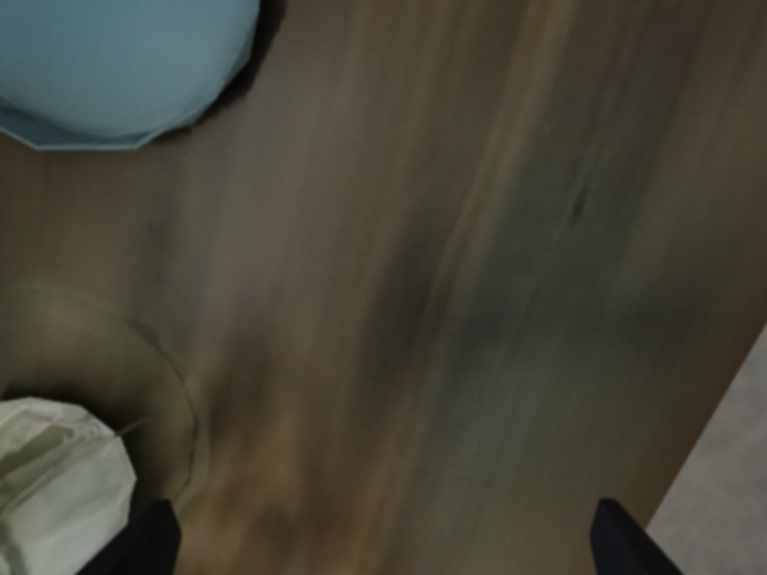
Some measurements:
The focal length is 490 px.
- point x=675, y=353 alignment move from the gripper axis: right: 12.9 centimeters / down: 5.3 centimeters
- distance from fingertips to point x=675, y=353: 17.8 centimeters
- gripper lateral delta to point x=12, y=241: left: 16.6 centimeters
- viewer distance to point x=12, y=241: 21.3 centimeters
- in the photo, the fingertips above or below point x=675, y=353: below
